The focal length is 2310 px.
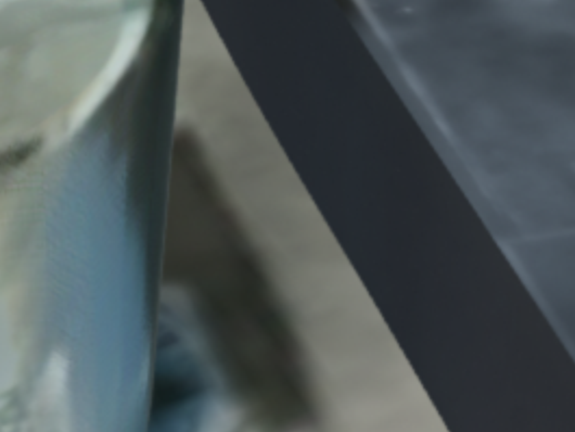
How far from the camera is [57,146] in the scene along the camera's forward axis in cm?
78.7

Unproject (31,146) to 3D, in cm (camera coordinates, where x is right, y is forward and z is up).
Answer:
(-8.7, 78.2, 2.3)

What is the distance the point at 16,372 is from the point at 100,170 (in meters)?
0.079

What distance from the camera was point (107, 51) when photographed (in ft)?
2.632

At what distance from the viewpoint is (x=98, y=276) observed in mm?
826

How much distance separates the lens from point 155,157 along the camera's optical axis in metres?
0.836

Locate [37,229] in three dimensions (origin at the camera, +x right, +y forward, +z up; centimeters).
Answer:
(-8.6, 79.5, -0.4)

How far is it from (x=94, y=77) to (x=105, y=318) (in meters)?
0.095

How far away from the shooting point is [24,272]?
0.800 m

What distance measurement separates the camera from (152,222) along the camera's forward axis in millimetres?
853

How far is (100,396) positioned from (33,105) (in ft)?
0.406

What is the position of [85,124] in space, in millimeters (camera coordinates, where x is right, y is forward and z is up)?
(-69, 792, 31)

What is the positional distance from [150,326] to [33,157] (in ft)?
0.400

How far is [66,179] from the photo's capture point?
0.794 metres

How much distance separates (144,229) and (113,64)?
0.242 feet

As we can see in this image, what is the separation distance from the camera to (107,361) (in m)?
0.848

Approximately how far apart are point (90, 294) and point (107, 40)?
0.299ft

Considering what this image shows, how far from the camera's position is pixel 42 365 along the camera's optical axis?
2.696 ft
